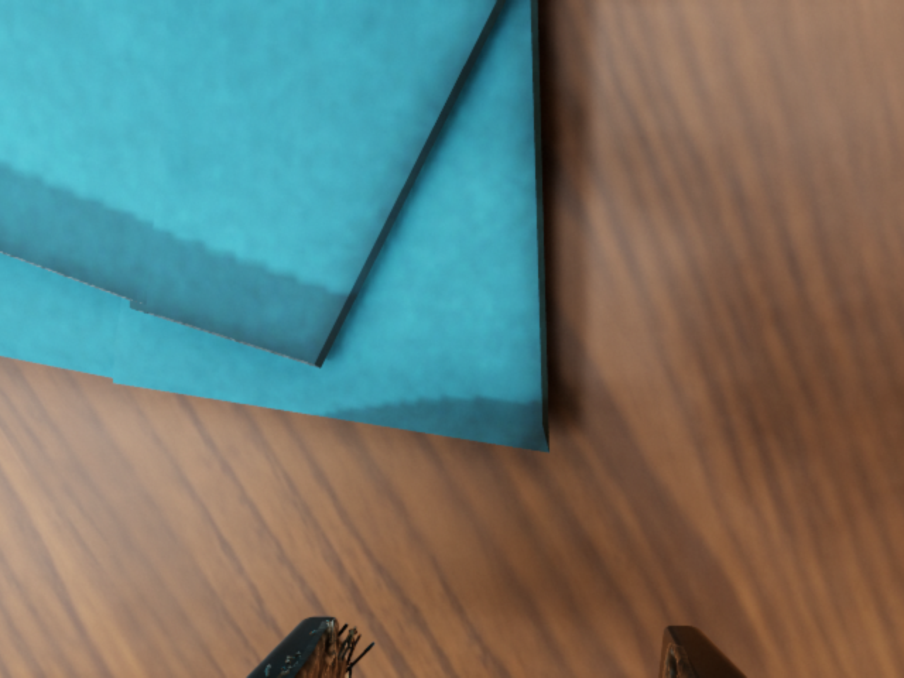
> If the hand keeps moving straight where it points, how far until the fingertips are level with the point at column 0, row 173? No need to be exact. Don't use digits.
Five centimetres
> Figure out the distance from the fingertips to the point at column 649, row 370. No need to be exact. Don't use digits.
Seven centimetres
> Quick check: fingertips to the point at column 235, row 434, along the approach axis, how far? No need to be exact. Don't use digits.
Seven centimetres
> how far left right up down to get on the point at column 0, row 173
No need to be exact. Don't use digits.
Left eight centimetres, up four centimetres
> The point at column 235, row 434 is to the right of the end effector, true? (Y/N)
N
